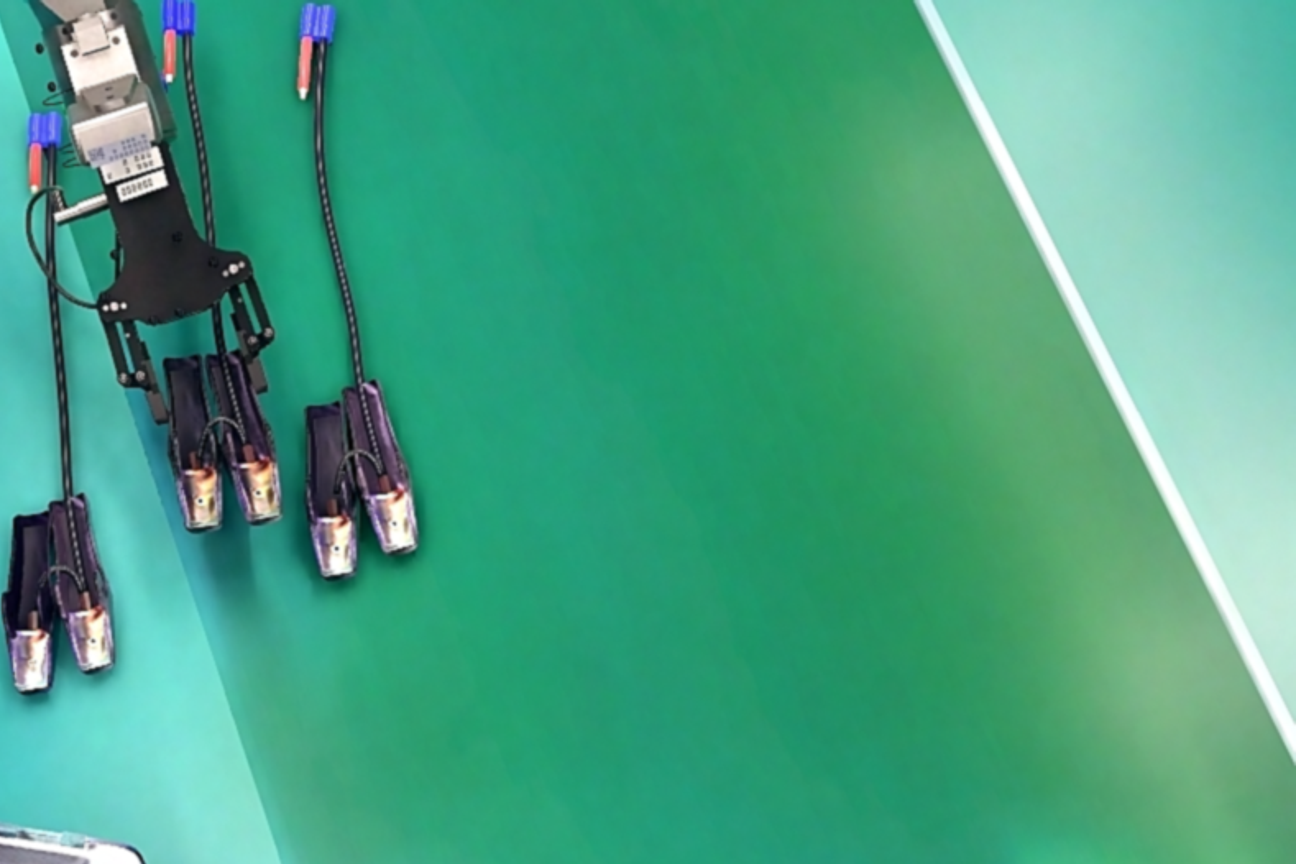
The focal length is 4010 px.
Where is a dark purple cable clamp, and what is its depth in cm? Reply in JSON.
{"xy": [395, 498], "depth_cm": 226.5}
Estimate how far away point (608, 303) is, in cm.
232.4
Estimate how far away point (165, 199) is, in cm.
224.9
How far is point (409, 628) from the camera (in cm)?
222.9
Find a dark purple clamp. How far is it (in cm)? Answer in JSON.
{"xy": [199, 452], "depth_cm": 223.8}
